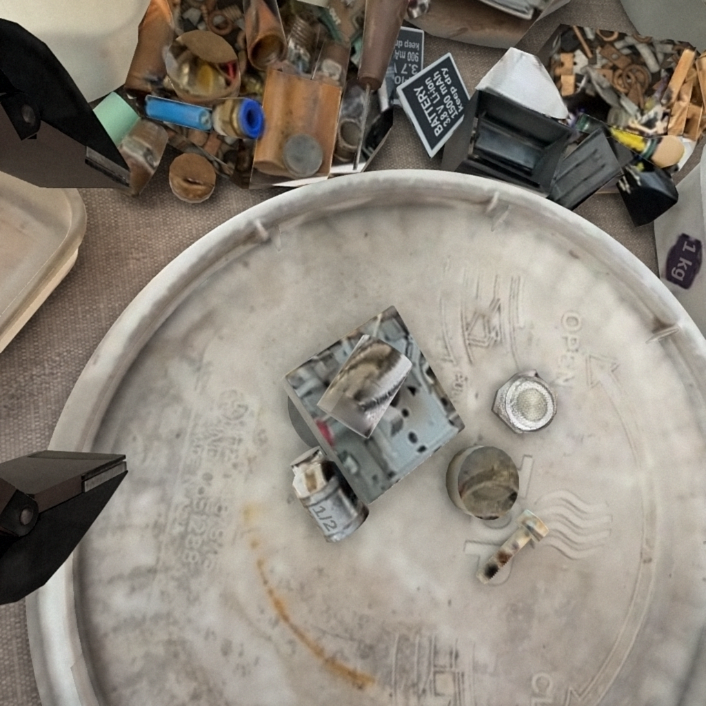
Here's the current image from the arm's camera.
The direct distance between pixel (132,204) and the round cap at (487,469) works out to 10.7 inches.
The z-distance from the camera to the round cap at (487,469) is 11.7 inches.
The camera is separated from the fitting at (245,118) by 11.0 inches.
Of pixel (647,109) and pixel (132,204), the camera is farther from pixel (647,109).
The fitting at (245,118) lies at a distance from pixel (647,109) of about 12.1 inches.
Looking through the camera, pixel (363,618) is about 11.2 inches away.
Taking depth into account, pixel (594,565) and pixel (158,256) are 13.5 inches apart.
